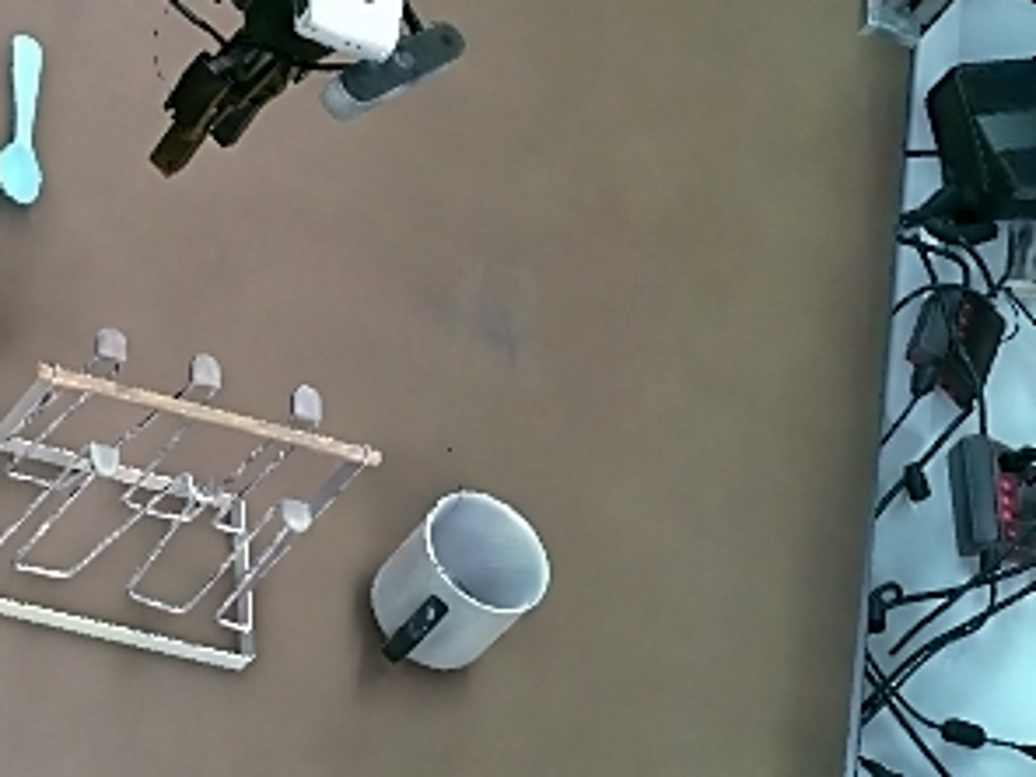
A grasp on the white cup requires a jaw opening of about 0.09 metres.
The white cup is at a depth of 4.55 metres.
